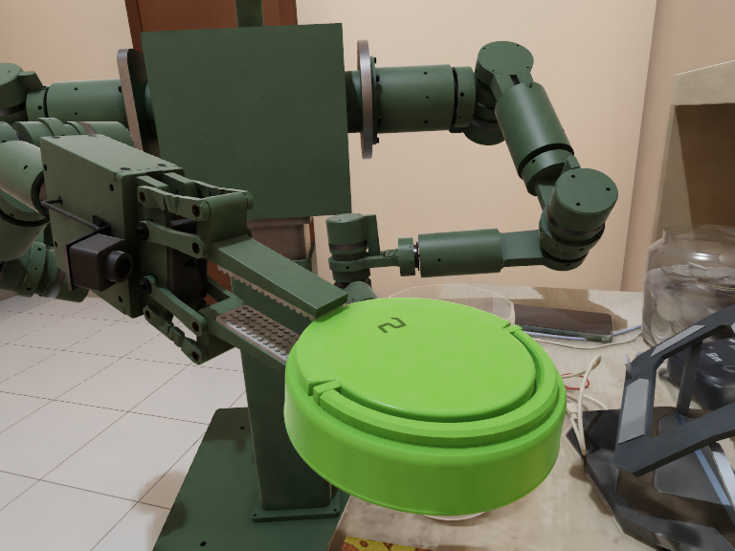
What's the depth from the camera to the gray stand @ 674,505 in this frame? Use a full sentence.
The distance between the lens and the gray stand @ 674,505 is 321 millimeters.

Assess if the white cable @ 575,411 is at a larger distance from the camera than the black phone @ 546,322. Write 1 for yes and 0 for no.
0

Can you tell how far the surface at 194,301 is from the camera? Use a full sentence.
The z-distance from the camera to the surface at 194,301 is 297 millimeters.

